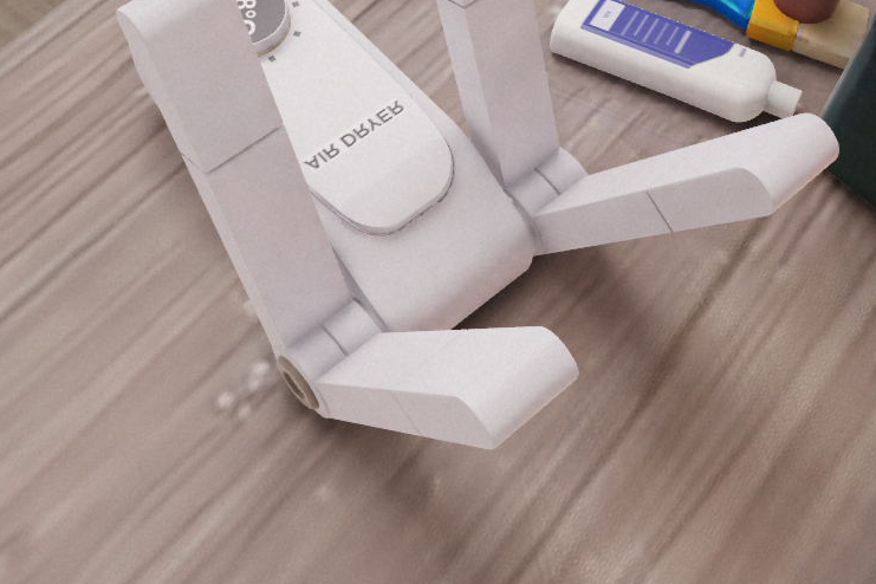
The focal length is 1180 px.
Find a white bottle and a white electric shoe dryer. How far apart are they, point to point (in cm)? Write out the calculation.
White bottle: pixel (698, 62), depth ≈ 64.9 cm
White electric shoe dryer: pixel (381, 240), depth ≈ 54.1 cm
Offset across the image ≈ 19.0 cm
Depth offset = 64.9 - 54.1 = 10.8 cm
Total distance = √(offset across the image² + depth offset²) = √(19.0² + 10.8²) = 21.9 cm
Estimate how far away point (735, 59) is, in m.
0.654
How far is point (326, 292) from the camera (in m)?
0.527
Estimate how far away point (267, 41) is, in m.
0.574
